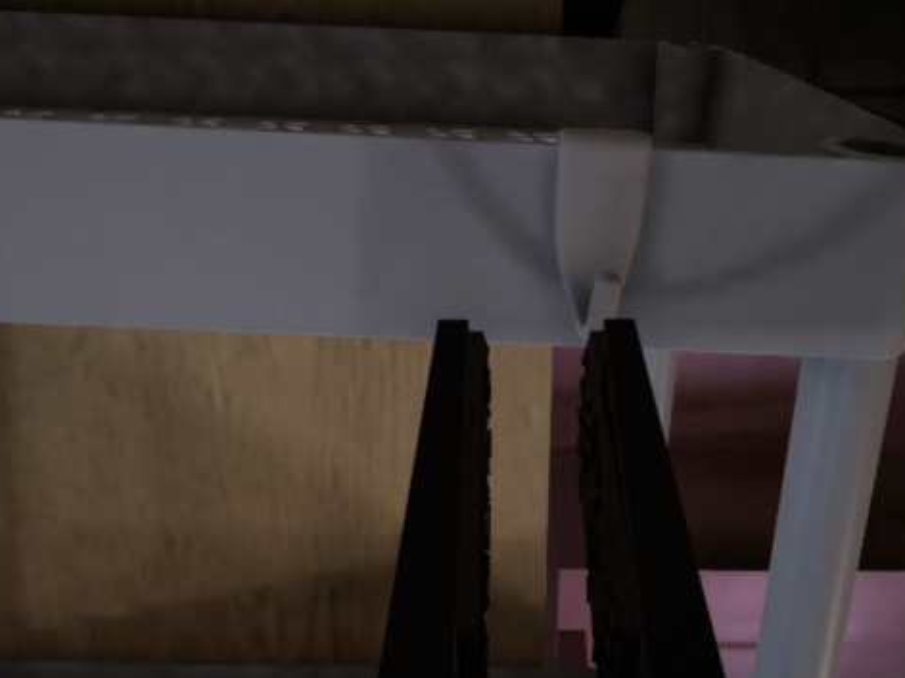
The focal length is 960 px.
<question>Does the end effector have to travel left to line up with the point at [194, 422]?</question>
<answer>yes</answer>
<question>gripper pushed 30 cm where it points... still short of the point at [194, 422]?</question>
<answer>no</answer>
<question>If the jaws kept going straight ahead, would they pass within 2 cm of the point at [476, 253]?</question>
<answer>yes</answer>
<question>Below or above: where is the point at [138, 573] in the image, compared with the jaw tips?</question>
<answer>below</answer>
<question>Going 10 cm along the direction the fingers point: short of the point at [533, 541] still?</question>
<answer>yes</answer>
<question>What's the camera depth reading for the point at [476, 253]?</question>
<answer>16.2 cm</answer>
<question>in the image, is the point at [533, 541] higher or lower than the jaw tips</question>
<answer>lower</answer>
